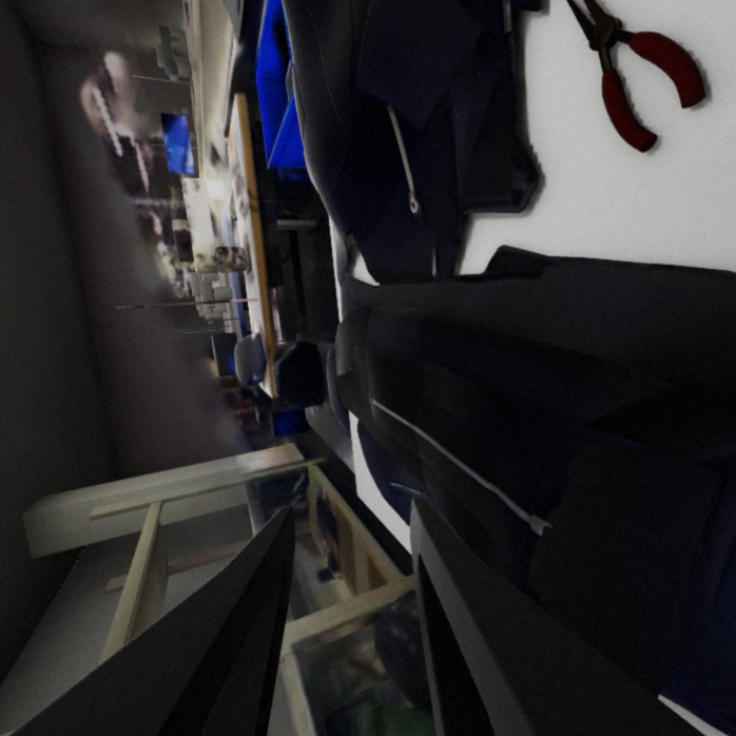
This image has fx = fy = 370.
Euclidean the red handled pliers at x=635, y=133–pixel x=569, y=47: 8.6 cm
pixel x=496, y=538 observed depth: 28.8 cm
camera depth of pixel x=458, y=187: 32.8 cm
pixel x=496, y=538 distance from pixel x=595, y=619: 9.2 cm
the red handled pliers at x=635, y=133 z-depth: 20.4 cm
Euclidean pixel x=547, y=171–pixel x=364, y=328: 33.3 cm
